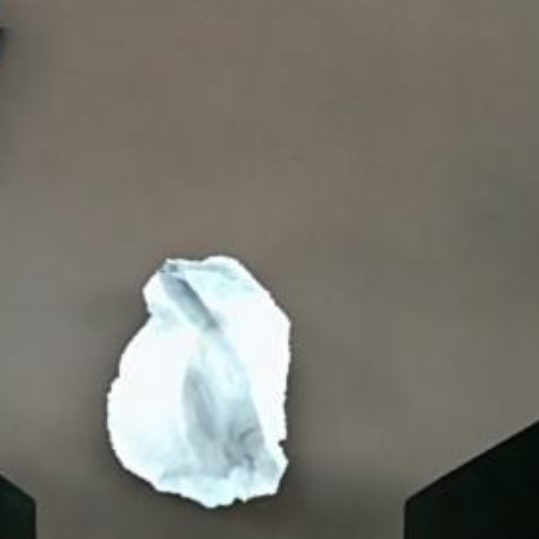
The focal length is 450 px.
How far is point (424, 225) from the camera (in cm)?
21.7
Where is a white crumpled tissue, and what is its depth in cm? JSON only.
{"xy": [187, 359], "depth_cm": 16.4}
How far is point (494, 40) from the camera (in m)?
0.280
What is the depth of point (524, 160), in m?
0.236
